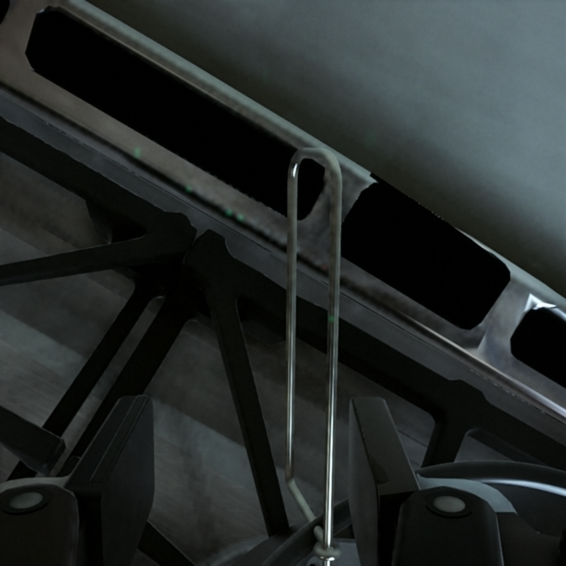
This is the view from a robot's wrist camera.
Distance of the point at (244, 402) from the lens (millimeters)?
267 mm
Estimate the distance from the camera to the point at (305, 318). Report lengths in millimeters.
288 mm
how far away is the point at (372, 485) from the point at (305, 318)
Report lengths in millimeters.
191 mm
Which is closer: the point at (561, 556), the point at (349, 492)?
The point at (561, 556)
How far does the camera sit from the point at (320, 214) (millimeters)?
287 mm
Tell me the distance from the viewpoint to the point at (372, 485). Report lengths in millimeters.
97 mm
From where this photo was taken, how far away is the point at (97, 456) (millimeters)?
102 mm
